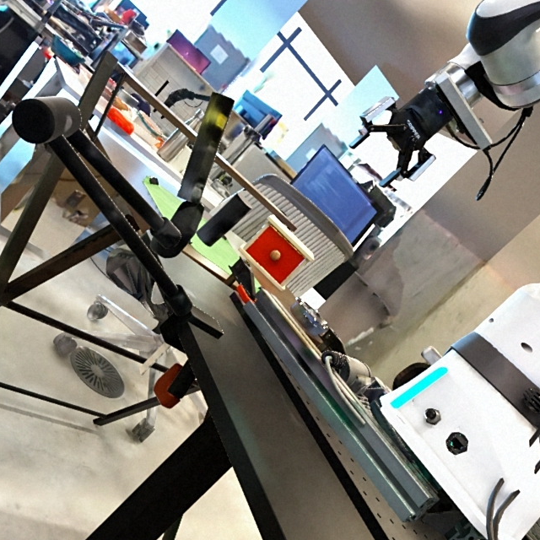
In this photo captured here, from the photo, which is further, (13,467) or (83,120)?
(13,467)

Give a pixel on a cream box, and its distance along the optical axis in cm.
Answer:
(275, 248), 127.6 cm

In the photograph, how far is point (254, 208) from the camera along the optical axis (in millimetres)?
1639

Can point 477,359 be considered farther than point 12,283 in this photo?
No

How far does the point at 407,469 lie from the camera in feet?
1.855

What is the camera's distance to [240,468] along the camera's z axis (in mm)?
418

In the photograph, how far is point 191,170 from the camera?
23.00 inches

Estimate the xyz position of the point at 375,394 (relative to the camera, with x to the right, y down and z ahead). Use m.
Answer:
(0.171, 0.202, 0.884)

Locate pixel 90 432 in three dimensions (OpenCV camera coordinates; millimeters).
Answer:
(-518, 469, 1546)

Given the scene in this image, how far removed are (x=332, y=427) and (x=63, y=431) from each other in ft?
3.555

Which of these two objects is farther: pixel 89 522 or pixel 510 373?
pixel 89 522

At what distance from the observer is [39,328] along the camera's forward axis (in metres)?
1.744

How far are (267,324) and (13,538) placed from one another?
0.803 metres

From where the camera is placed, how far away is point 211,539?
160.6cm

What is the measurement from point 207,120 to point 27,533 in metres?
1.008

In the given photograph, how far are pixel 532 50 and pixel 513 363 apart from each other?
479 mm

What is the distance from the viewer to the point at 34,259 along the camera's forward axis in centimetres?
208.1

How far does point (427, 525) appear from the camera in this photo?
0.610 meters
